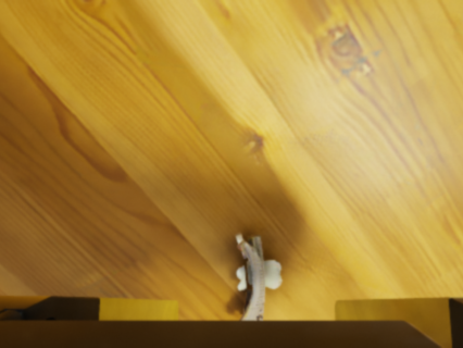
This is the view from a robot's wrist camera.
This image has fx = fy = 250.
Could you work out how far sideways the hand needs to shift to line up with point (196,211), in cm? left: 3.0
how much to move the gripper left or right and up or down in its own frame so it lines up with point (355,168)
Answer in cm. right: 5.2 and up: 6.5
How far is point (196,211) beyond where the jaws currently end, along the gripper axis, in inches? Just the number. 0.9
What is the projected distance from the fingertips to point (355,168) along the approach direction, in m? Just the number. 0.016
